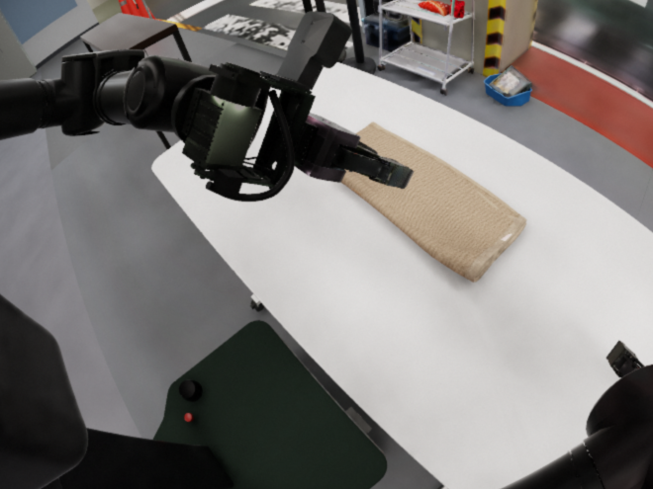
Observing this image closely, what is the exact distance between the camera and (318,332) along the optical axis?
0.522 m

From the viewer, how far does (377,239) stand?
0.593 m

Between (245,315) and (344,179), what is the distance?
3.138 feet

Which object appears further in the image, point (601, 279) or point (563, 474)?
point (601, 279)

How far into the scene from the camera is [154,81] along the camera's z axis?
0.273 m

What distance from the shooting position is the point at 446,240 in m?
0.544

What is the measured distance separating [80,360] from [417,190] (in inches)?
68.18

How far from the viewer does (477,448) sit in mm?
391

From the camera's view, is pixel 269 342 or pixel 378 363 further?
pixel 269 342

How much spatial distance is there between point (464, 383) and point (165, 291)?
1.465 metres

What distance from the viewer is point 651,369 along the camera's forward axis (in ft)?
0.455

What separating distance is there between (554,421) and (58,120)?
2.760 ft

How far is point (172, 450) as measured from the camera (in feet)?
2.181

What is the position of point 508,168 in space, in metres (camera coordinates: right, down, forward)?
(0.363, -0.148, 0.630)

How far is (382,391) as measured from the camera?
45.9 centimetres

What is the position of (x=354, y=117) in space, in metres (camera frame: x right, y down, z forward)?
(0.067, -0.294, 0.779)

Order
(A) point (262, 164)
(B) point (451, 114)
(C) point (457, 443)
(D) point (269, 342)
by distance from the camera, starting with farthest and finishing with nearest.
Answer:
1. (D) point (269, 342)
2. (B) point (451, 114)
3. (C) point (457, 443)
4. (A) point (262, 164)
